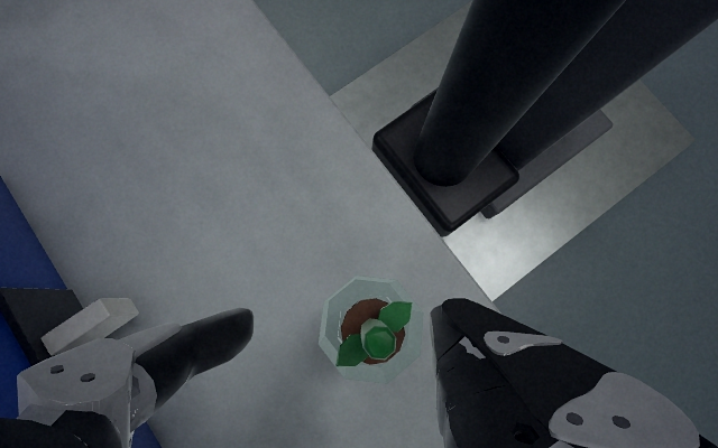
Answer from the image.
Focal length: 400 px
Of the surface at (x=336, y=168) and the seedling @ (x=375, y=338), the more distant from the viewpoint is the surface at (x=336, y=168).
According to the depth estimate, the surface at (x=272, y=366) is 0.221 metres from the camera.
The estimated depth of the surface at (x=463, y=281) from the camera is 0.230 metres.
